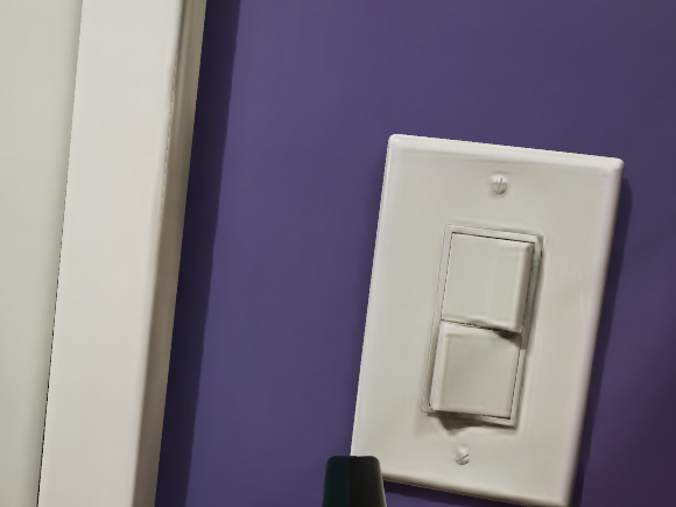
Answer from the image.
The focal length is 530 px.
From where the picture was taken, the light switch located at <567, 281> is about 18 centimetres away.
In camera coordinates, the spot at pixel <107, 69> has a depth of 19 centimetres.
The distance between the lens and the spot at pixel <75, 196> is 19 centimetres.
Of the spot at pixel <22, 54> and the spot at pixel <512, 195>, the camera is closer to the spot at pixel <512, 195>.
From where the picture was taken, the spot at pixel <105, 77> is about 19 centimetres away.
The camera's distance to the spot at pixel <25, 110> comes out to 22 centimetres.
